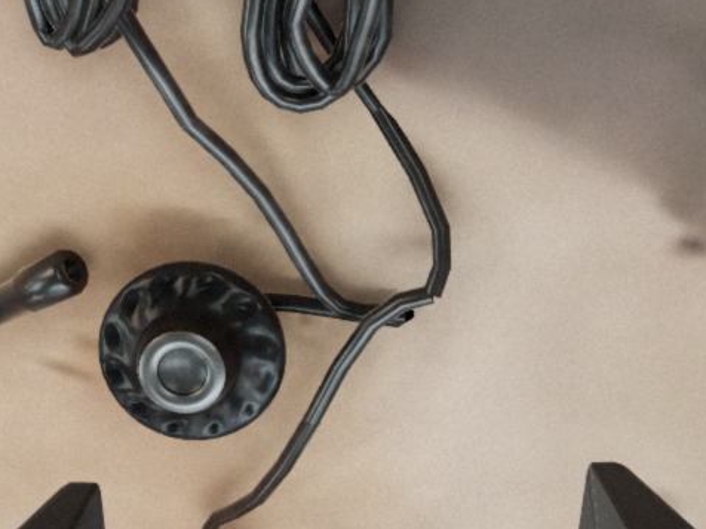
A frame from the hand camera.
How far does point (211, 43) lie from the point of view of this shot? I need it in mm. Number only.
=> 251
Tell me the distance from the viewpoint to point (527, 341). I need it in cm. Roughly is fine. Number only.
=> 27
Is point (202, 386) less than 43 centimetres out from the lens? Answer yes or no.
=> Yes.
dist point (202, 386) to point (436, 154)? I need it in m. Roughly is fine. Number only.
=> 0.07
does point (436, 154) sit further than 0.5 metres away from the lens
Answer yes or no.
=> No.
